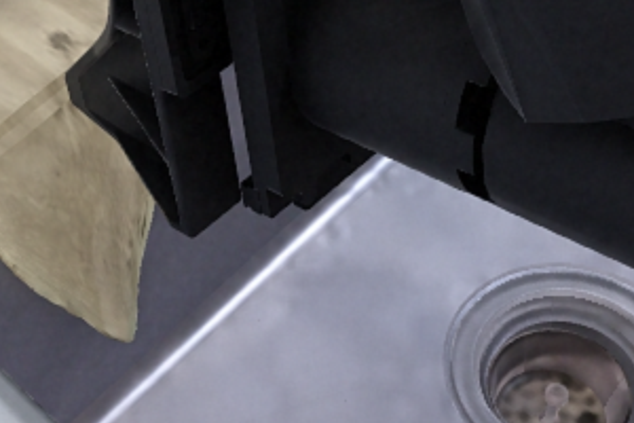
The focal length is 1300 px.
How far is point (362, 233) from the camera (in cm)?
66.2
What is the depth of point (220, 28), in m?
0.326
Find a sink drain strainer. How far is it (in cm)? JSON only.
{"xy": [586, 400], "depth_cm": 65.3}
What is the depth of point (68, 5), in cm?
47.8
